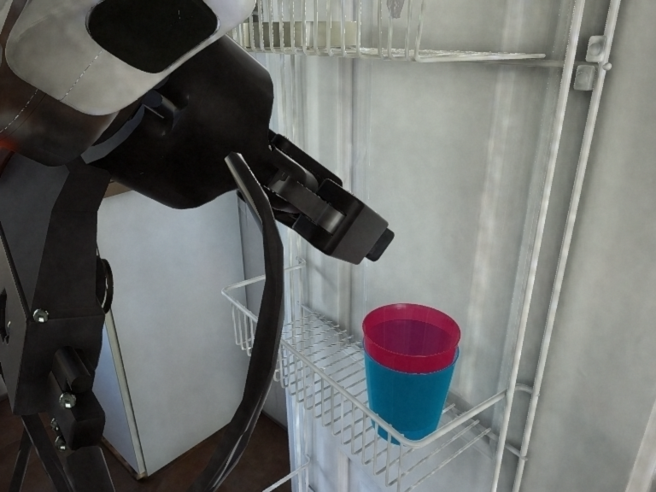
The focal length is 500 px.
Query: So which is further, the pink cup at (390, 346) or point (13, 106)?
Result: the pink cup at (390, 346)
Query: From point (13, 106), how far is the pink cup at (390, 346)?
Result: 353mm
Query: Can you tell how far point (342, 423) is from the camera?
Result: 403mm
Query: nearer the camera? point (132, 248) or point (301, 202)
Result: point (301, 202)
